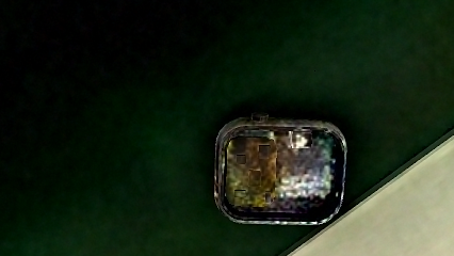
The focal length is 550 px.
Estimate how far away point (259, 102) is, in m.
0.198
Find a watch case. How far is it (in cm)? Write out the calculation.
Location: (272, 179)
Edge pixels: (215, 167), (345, 170)
Size in pixels = √((345 - 215)² + (170 - 167)²) = 130 px
True size ≈ 4.5 cm
Depth = focal length × true size / size in pixels = 550 × 4.5 / 130 = 19.0 cm
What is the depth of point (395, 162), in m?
0.205
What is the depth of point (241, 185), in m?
0.198
